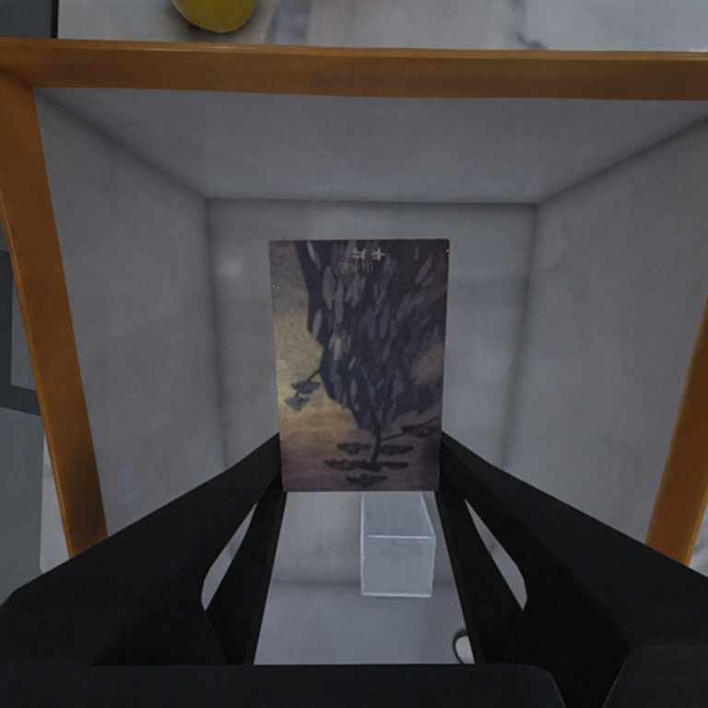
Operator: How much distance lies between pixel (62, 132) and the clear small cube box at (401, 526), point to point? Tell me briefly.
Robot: Just about 23.0 centimetres.
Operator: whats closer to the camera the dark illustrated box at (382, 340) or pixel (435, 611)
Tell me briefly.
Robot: The dark illustrated box at (382, 340) is the nearer one.
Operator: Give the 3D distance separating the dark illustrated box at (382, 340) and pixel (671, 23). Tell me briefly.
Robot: Around 25.1 centimetres, point to point.
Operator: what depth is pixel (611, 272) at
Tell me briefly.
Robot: It's roughly 12.4 centimetres from the lens.
